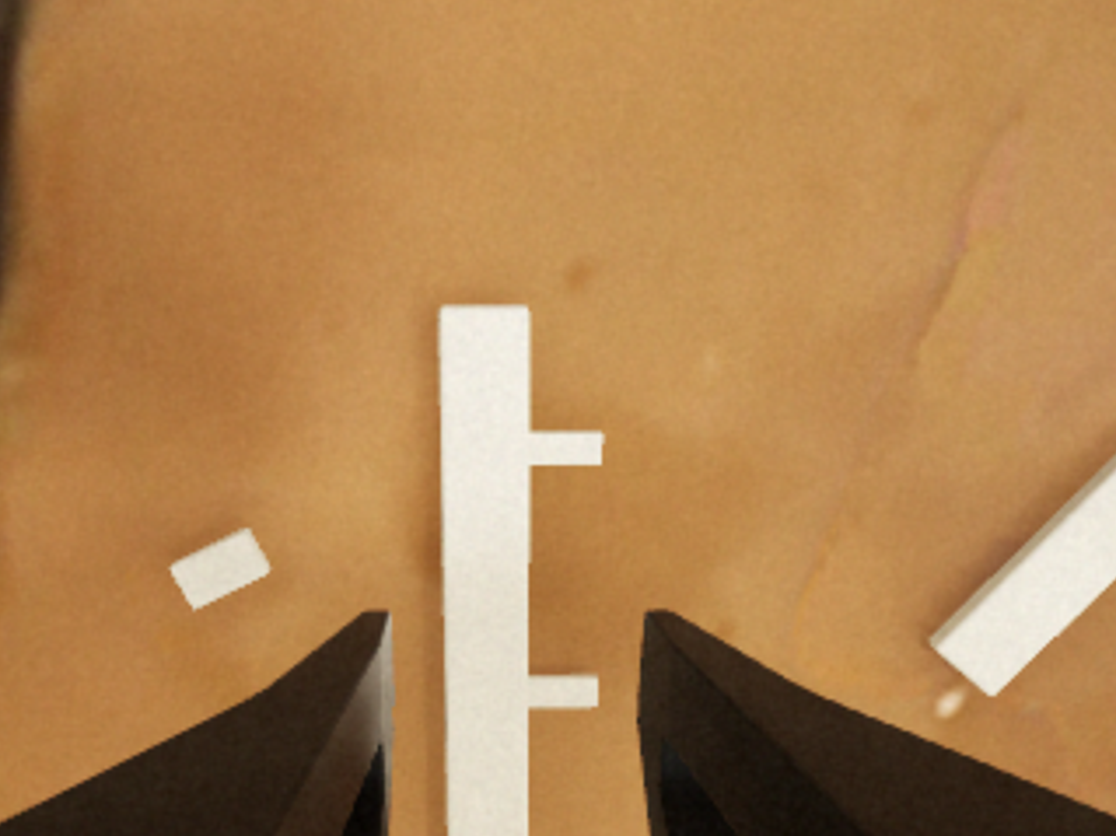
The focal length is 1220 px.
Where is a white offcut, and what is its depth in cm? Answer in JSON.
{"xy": [201, 582], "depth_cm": 16.5}
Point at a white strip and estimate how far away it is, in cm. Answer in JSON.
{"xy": [1086, 529], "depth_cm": 16.2}
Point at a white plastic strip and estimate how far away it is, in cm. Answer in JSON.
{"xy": [498, 344], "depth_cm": 15.6}
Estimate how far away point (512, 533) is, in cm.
16.3
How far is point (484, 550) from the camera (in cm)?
16.3
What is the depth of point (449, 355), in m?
0.157
